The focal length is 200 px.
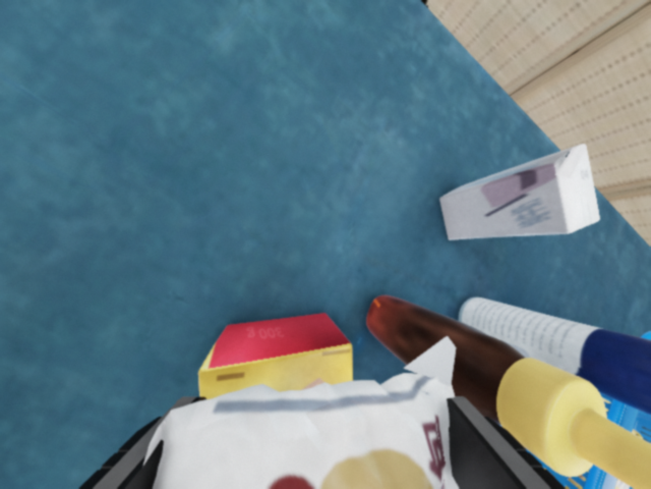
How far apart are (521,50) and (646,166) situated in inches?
19.88

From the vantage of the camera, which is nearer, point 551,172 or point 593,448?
point 593,448

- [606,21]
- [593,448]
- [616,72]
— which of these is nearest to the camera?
[593,448]

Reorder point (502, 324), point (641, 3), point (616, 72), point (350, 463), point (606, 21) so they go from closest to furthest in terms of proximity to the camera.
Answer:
point (350, 463) → point (502, 324) → point (641, 3) → point (606, 21) → point (616, 72)

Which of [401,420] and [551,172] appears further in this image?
[551,172]

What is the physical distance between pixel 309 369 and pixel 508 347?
11.7cm

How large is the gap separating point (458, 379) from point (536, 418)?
3.3cm

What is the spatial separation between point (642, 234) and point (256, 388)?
131.0 centimetres

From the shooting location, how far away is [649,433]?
0.31 metres

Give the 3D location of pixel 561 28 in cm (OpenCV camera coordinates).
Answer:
(60.5, -55.3, 51.8)

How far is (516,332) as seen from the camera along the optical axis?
7.56 inches

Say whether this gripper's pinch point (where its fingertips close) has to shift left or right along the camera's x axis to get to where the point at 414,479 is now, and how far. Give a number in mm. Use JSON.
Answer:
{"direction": "right", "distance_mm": 22}

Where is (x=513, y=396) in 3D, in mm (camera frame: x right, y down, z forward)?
(85, 69, 92)

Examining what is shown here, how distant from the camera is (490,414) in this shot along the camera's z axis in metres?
0.10

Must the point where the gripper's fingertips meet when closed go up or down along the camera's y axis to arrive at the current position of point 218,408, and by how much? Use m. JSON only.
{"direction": "up", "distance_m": 0.017}

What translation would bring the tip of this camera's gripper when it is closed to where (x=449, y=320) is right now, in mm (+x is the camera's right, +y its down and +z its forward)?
(86, -9, 65)

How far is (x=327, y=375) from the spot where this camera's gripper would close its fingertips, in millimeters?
66

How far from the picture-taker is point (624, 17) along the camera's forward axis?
458 millimetres

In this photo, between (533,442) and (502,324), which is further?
(502,324)

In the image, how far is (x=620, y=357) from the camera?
13.6 centimetres

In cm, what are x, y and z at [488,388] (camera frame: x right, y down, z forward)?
(8.3, 7.3, 10.3)

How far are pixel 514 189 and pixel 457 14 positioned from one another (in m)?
0.81

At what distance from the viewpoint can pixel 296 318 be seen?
0.20 meters

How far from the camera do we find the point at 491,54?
63.3 centimetres

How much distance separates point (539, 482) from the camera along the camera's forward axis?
43 mm

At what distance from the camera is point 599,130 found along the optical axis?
609 mm

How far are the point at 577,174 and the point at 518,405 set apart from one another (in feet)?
0.57
